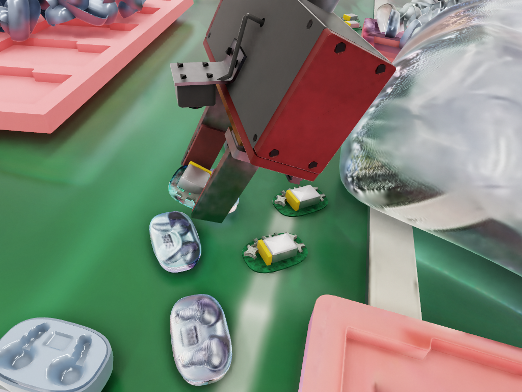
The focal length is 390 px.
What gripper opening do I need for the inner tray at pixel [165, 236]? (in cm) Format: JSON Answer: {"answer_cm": 3.6}
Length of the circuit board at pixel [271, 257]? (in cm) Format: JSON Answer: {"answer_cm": 5.3}
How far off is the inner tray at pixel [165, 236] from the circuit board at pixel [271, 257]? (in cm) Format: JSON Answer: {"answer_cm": 8.5}
